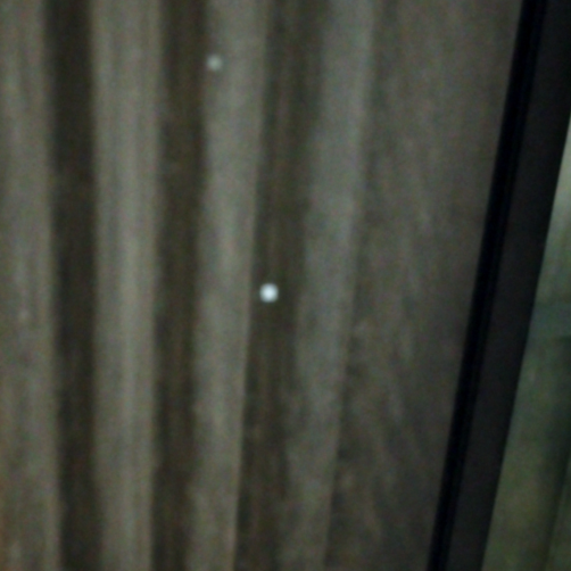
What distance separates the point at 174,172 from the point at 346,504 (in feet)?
2.88

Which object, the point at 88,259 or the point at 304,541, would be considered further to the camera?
the point at 304,541

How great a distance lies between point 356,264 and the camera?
1.99 metres

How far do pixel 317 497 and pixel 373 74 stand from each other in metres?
0.89

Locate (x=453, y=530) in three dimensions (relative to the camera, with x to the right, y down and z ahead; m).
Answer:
(0.338, 0.493, 2.102)

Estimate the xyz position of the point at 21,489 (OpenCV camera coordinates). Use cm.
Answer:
(-50.2, 38.7, 195.4)

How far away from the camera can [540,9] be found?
5.381 ft

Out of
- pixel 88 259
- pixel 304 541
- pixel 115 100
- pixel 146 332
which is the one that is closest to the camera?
pixel 115 100

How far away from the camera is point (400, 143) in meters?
1.89

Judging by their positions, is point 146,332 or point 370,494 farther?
point 370,494

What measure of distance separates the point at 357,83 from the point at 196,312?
0.51m

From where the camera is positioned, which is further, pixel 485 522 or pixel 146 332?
pixel 485 522

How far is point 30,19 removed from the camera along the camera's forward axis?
160.0cm

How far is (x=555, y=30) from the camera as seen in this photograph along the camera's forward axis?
1.65 metres

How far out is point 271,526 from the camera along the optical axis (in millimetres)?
2220

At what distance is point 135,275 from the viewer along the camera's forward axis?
1822mm

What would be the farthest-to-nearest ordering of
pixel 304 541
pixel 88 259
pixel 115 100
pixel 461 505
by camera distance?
pixel 304 541 > pixel 461 505 > pixel 88 259 > pixel 115 100

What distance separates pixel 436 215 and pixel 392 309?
214 mm

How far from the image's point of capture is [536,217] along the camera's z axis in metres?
1.81

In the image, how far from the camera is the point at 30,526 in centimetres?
199.9

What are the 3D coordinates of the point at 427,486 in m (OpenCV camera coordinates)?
(0.305, 0.432, 2.245)

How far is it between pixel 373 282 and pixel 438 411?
33.1cm

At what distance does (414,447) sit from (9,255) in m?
0.95
